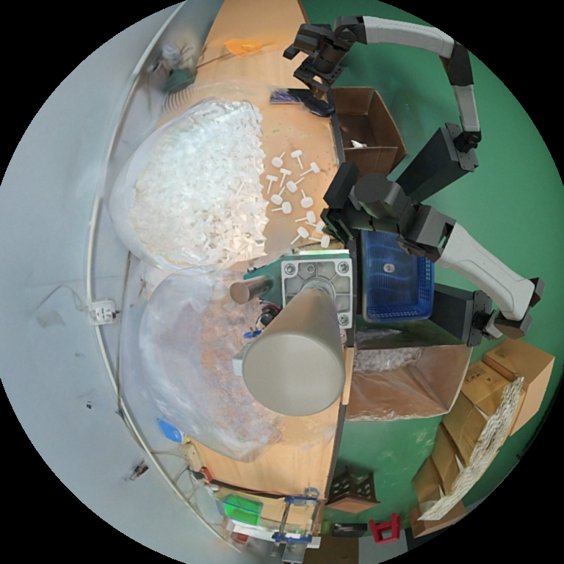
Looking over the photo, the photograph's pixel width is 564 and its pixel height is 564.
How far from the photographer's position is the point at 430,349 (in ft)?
2.86

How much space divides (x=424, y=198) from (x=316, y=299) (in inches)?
47.23

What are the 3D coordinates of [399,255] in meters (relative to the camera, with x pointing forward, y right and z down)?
(0.694, 0.452, -0.103)

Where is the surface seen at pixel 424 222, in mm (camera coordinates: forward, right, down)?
(245, 211, -89)

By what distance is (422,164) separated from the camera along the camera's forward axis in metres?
0.64

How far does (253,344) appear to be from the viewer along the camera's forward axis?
0.06 metres

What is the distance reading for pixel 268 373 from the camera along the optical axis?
0.198ft

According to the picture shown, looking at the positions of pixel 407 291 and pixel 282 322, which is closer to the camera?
pixel 282 322

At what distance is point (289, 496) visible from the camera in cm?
69.6

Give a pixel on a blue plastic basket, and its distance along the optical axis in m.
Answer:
(377, 284), 0.722 m

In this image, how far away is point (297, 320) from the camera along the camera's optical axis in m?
0.07

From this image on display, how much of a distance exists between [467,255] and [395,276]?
0.53 m

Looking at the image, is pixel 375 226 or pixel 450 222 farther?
pixel 375 226

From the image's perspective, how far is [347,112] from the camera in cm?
69.0

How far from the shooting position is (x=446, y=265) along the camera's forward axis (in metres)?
0.24

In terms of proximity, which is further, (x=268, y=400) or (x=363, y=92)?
(x=363, y=92)

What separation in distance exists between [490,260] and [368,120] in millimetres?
877

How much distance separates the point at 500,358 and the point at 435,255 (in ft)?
5.32
